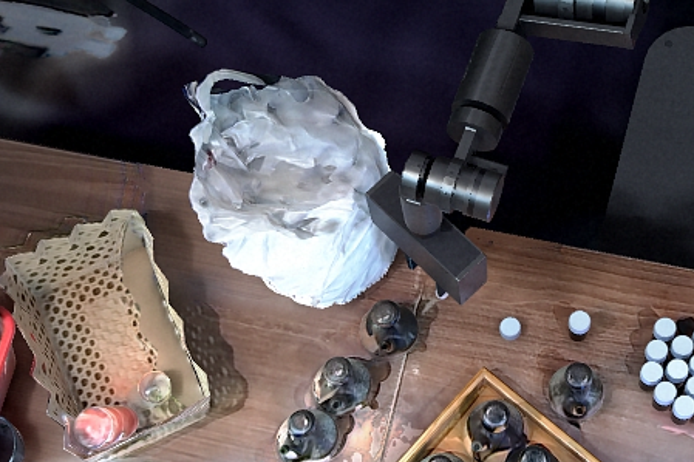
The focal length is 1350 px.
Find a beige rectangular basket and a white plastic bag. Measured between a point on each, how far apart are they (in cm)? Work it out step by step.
Beige rectangular basket: pixel (122, 298), depth ~ 180.8 cm
White plastic bag: pixel (312, 184), depth ~ 170.2 cm
Difference across the image ~ 29.5 cm
Depth difference = 180.8 - 170.2 = 10.6 cm
Total distance = sqrt(difference across the image**2 + depth difference**2) = sqrt(29.5**2 + 10.6**2) = 31.3 cm
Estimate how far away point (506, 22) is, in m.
1.410
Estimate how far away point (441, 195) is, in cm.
135.2
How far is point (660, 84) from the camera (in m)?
2.167
